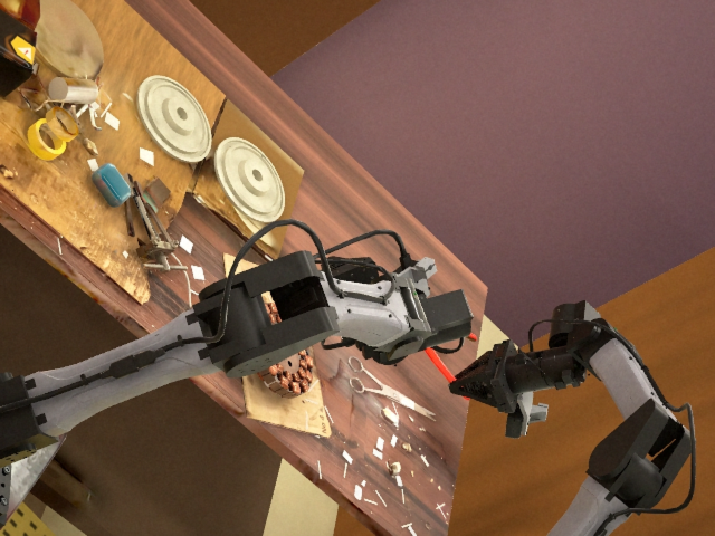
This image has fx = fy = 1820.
The range from the camera to the spot at pixel (32, 85) is 2.35 m.
The camera is separated from the spot at pixel (394, 475) by 2.57 m.
The actual distance between the yellow tape roll at (34, 139) and the spot at pixel (219, 185) is close to 0.35 m.
The silvery-grey cylinder at (67, 88) sits 2.34 m from the camera.
The estimated depth of the metal bearing puller at (156, 250) from the camera is 2.36 m.
The yellow tape roll at (34, 139) sits 2.29 m from the camera.
Looking through the camera, the spot at pixel (143, 42) is about 2.57 m away.
